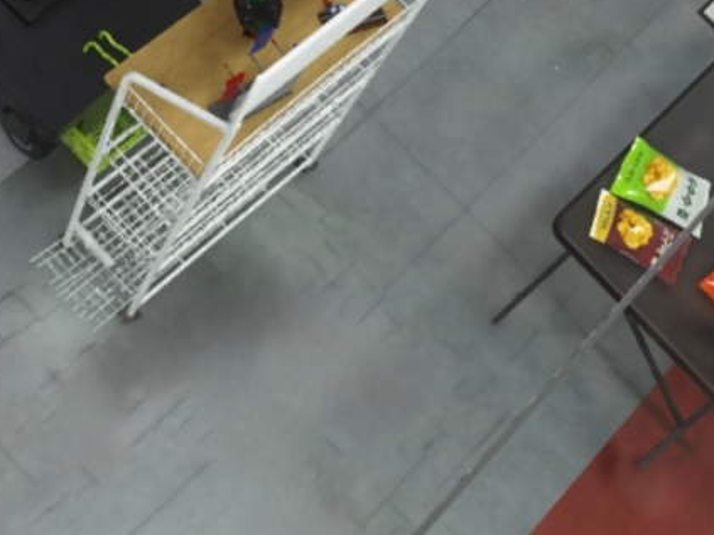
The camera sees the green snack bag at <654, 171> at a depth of 3.6 m.
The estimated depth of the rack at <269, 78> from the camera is 2.6 m.
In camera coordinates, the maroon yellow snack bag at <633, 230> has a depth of 3.5 m.
